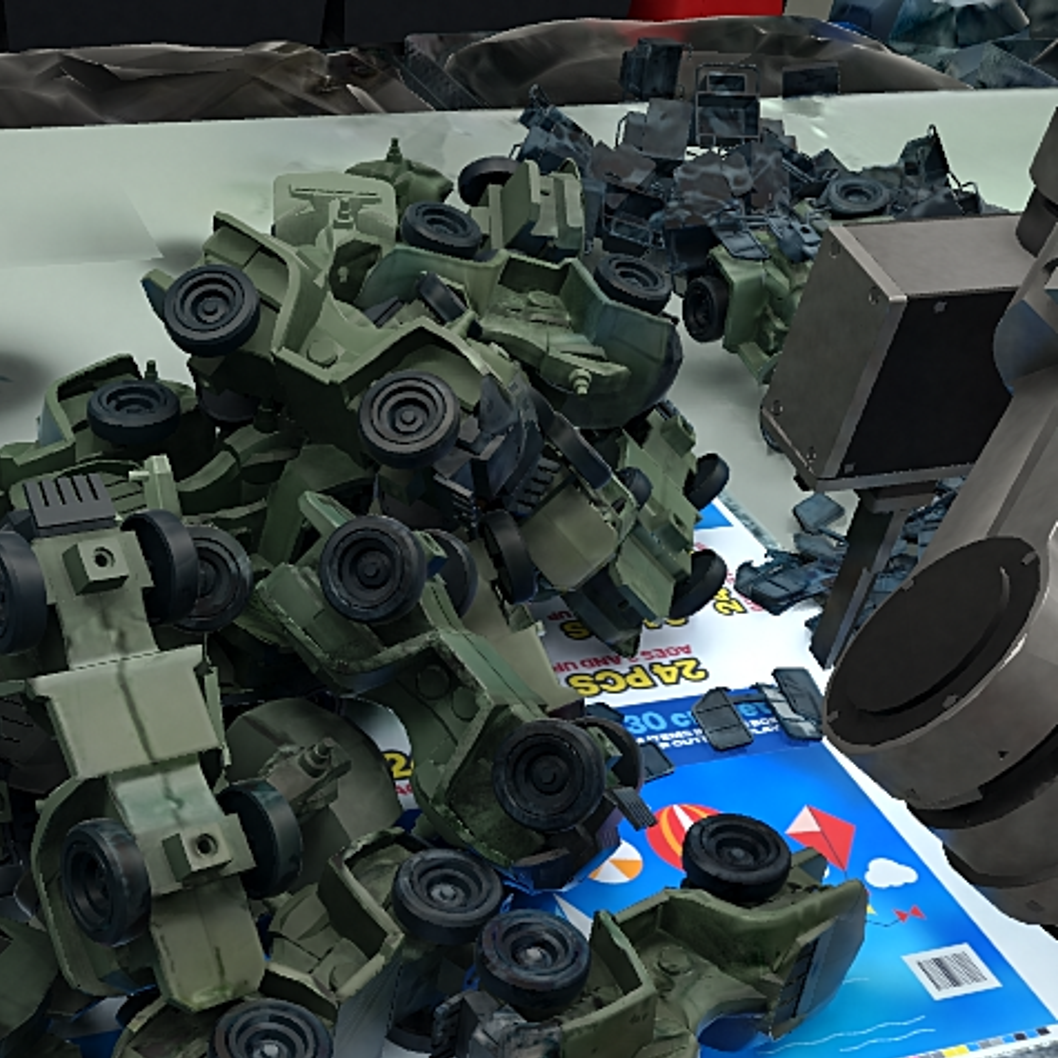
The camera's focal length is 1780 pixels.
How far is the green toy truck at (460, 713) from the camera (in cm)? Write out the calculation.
Real size ≈ 17.6 cm
Edges: (313, 545), (596, 868)
Apparent size = sqrt((596 - 313)^2 + (868 - 545)^2) = 429 px
Distance from the camera = focal length * real size / apparent size = 1780 * 17.6 / 429 = 73.0 cm
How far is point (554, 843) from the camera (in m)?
0.716
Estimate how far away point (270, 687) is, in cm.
85.3
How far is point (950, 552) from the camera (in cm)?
41.0
